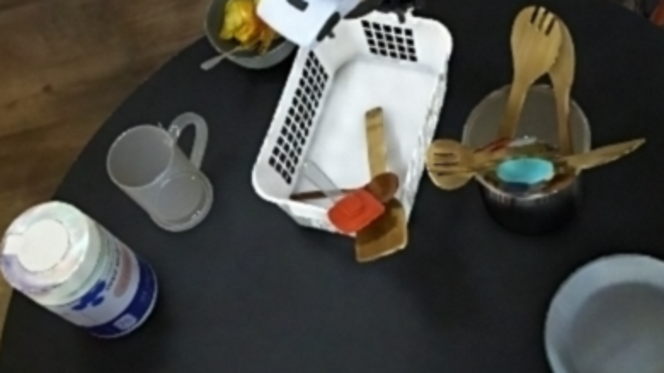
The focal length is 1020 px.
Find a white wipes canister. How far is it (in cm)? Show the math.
Pixel: (65, 256)
Edges: (51, 311), (106, 229)
Apparent size = √((106 - 51)² + (311 - 229)²) = 99 px
Real size ≈ 10.8 cm
Distance = focal length · real size / apparent size = 1020 · 10.8 / 99 = 111.3 cm
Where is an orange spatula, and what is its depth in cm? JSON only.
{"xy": [348, 217], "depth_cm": 117.5}
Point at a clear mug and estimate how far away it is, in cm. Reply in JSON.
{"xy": [138, 162], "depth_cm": 132.4}
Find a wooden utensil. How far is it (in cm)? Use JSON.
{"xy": [560, 72], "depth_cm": 113.8}
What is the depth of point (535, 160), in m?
1.030
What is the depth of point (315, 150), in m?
1.384
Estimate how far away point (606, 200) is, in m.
1.292
